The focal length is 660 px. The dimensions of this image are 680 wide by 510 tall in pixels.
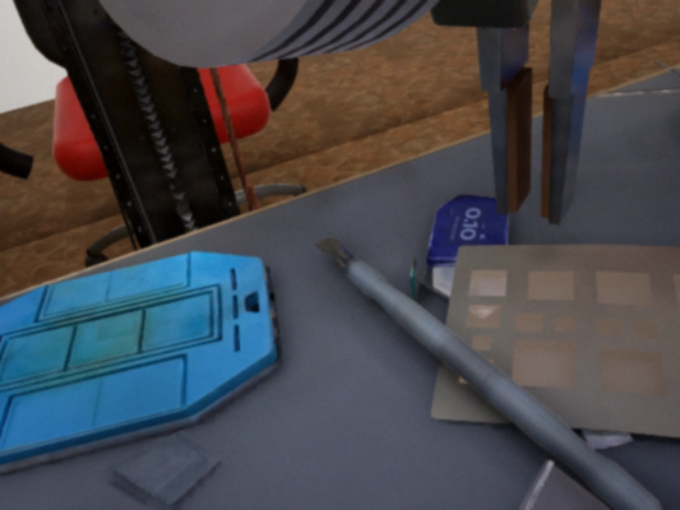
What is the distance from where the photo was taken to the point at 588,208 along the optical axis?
10.94 inches

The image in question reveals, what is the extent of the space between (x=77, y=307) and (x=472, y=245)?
0.524 ft

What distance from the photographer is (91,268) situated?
305mm

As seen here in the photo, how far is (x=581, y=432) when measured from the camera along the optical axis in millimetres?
189

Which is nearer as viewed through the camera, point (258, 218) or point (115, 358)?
point (115, 358)

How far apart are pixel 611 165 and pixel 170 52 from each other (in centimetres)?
27.1

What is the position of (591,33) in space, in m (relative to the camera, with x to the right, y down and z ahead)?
(0.073, -0.064, 0.189)

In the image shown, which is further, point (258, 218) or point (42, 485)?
point (258, 218)

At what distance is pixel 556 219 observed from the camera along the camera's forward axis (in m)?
0.217

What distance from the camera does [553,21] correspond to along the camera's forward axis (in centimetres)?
17.5

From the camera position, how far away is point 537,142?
331mm

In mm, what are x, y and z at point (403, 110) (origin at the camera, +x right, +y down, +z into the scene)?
(205, -465, 2115)

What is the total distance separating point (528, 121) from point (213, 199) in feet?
2.403

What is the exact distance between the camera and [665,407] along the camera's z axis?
18.7 cm

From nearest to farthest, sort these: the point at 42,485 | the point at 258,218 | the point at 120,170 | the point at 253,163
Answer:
1. the point at 42,485
2. the point at 258,218
3. the point at 120,170
4. the point at 253,163

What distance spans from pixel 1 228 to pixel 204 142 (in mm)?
1322

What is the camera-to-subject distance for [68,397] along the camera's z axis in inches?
8.89
